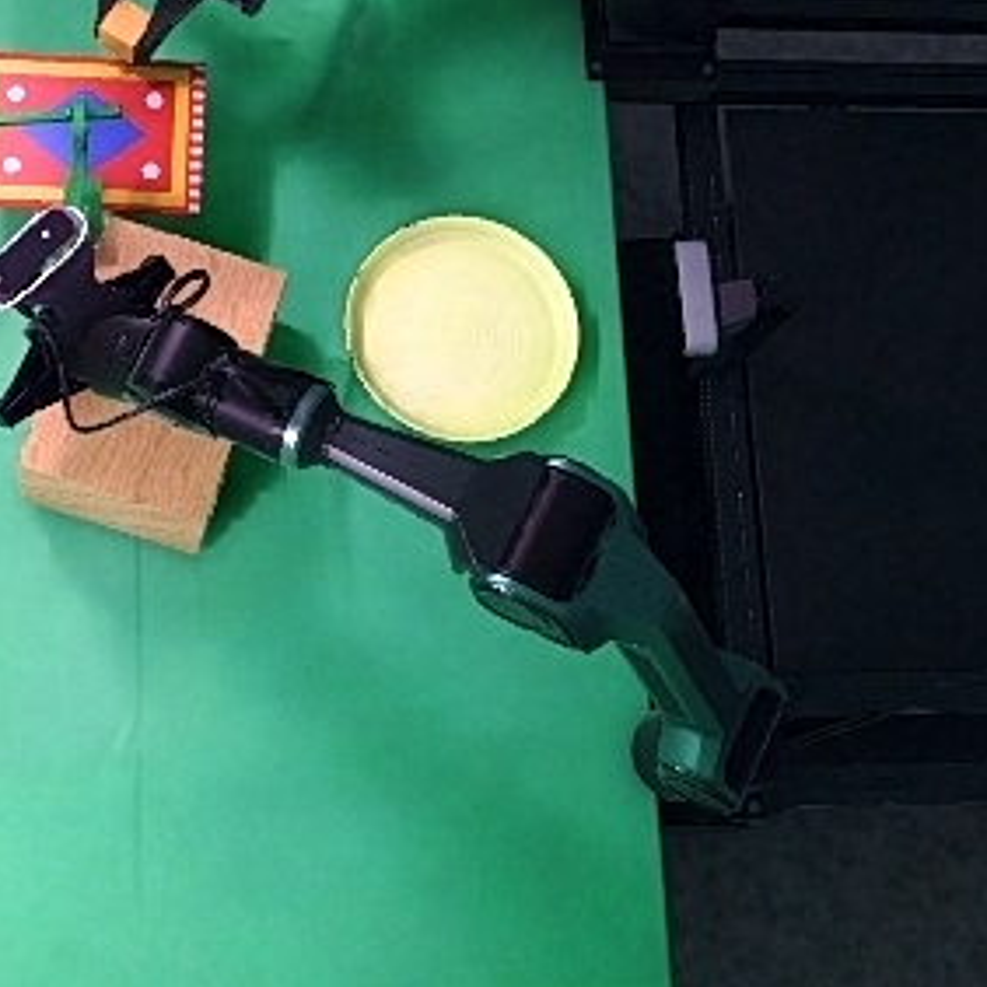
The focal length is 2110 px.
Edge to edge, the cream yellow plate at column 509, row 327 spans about 18 cm.
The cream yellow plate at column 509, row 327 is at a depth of 167 cm.
